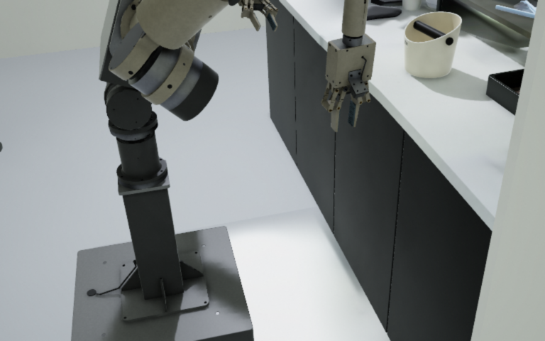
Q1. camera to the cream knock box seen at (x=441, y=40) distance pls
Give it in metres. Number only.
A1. 1.6

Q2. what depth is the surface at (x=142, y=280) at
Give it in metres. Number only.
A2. 1.8

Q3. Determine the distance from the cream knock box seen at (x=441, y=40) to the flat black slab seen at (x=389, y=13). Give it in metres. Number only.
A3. 0.6

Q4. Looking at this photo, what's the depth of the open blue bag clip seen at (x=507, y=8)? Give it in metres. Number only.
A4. 1.7

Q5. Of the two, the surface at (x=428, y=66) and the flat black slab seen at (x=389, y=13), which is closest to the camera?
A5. surface at (x=428, y=66)

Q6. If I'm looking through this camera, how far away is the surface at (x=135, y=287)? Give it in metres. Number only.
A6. 1.8

